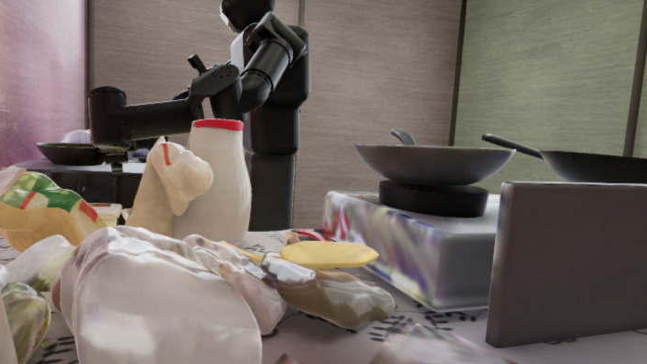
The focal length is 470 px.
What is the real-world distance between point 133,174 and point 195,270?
1088mm

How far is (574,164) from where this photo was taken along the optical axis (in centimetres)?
69.5

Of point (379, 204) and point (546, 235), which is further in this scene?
point (379, 204)

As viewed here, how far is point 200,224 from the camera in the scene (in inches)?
31.94

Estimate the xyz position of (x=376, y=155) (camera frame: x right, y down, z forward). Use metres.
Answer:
(0.081, -0.041, 0.712)

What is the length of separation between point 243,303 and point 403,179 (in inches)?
14.72

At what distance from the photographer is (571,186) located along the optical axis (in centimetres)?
50.7

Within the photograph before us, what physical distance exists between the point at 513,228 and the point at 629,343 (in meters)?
0.21

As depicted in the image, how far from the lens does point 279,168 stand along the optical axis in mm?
1460

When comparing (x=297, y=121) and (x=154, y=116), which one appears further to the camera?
(x=297, y=121)

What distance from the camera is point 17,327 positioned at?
0.42m

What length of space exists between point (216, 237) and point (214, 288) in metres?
0.41

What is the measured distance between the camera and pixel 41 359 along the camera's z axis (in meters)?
0.43

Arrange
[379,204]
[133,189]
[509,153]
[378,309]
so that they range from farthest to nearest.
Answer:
[133,189]
[379,204]
[509,153]
[378,309]

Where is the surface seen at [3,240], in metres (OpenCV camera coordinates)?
(-0.573, 0.105, 0.840)

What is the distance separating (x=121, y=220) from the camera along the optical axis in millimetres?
1436

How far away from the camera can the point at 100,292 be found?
351 millimetres
